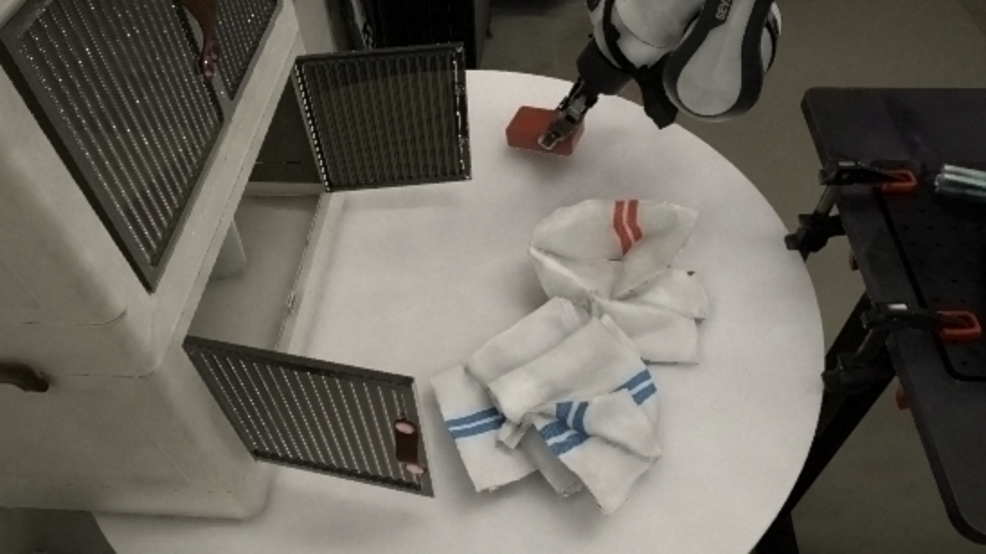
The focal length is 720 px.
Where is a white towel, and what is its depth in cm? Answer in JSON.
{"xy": [616, 394], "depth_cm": 69.3}
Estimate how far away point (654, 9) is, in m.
0.795
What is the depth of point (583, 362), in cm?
75.6
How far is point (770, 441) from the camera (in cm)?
75.1
